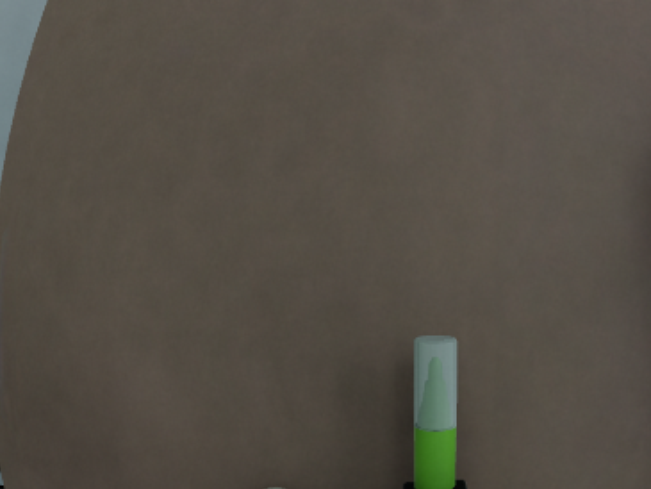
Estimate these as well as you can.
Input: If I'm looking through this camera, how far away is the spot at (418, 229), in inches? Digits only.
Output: 8.4
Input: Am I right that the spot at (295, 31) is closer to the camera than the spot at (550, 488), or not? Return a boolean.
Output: false
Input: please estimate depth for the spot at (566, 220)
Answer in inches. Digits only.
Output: 7.8
